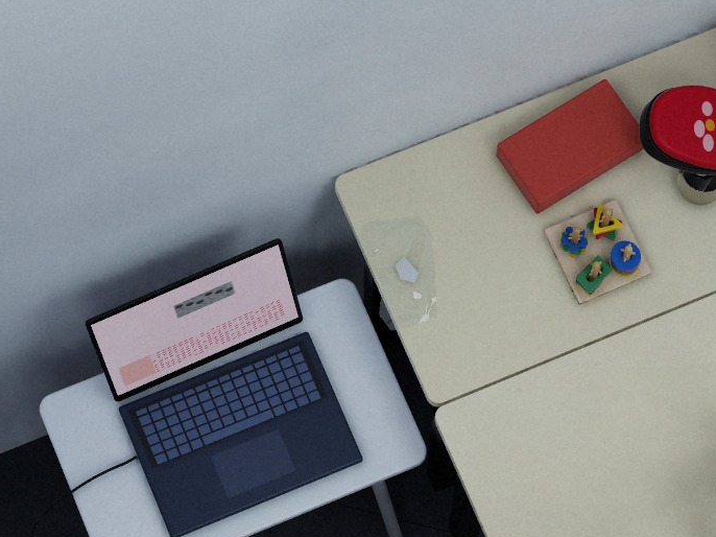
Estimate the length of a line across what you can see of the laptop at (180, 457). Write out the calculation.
Real size ≈ 22.2 cm
Edges: (154, 392), (208, 525)
Size in the image = √((208 − 154)² + (525 − 392)²) = 144 px
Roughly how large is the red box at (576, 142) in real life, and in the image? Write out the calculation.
Real size ≈ 20.5 cm
Edges: (513, 181), (628, 110)
Size in the image = √((628 − 513)² + (181 − 110)²) = 135 px
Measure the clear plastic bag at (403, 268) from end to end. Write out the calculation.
Real size ≈ 16.8 cm
Edges: (389, 219), (419, 322)
Size in the image = √((419 − 389)² + (322 − 219)²) = 107 px
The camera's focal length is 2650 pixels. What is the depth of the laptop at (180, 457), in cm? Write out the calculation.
Depth = focal length × real size ÷ size in the image = 2650 × 22.2 ÷ 144 = 408.5 cm
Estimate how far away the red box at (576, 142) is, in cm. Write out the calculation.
Depth = focal length × real size ÷ size in the image = 2650 × 20.5 ÷ 135 = 402.4 cm
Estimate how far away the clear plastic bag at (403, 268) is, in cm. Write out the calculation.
Depth = focal length × real size ÷ size in the image = 2650 × 16.8 ÷ 107 = 416.1 cm
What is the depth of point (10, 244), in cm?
372.2
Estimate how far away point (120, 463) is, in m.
4.015
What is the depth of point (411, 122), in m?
3.955
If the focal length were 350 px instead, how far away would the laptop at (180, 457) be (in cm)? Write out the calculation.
Depth = focal length × real size ÷ size in the image = 350 × 22.2 ÷ 144 = 54.0 cm
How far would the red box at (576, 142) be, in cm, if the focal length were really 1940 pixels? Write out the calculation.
Depth = focal length × real size ÷ size in the image = 1940 × 20.5 ÷ 135 = 294.6 cm
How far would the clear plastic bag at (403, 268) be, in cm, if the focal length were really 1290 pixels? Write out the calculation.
Depth = focal length × real size ÷ size in the image = 1290 × 16.8 ÷ 107 = 202.5 cm
